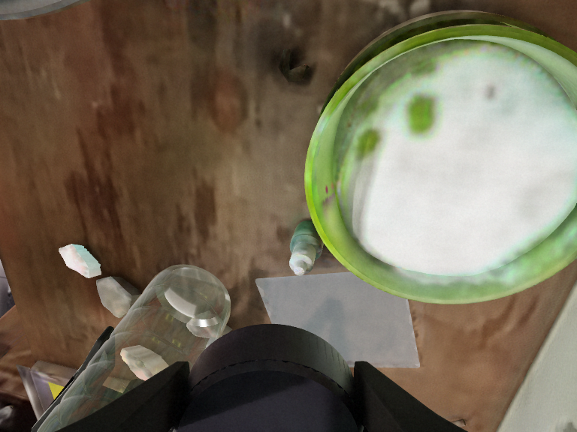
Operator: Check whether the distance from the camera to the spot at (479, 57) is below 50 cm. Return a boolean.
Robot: true
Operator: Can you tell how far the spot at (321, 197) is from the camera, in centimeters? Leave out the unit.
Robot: 25.8
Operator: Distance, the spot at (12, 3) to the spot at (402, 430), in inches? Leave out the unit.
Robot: 6.1
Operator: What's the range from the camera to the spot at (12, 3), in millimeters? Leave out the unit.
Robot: 130
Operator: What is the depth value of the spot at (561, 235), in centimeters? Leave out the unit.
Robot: 24.2
